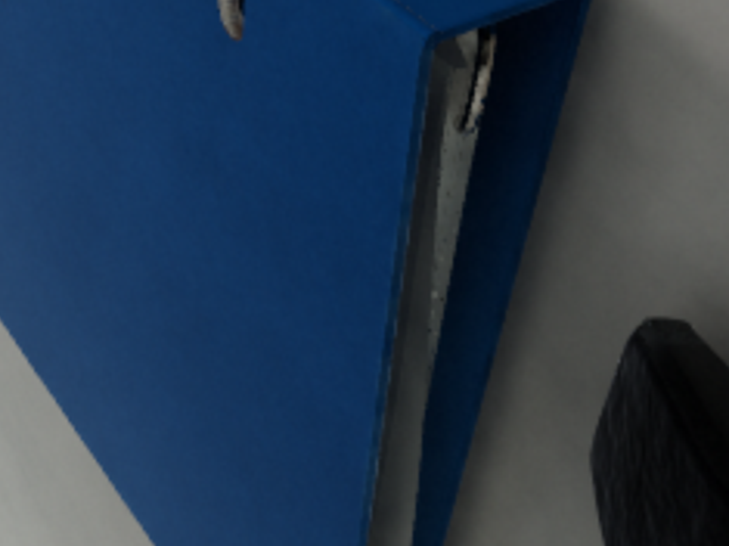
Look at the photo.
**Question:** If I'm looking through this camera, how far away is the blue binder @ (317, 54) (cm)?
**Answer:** 13.8 centimetres

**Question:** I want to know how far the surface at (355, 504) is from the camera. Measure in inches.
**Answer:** 6.9 inches

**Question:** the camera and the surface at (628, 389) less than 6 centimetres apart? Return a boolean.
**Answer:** false

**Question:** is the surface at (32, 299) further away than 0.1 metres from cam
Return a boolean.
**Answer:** true

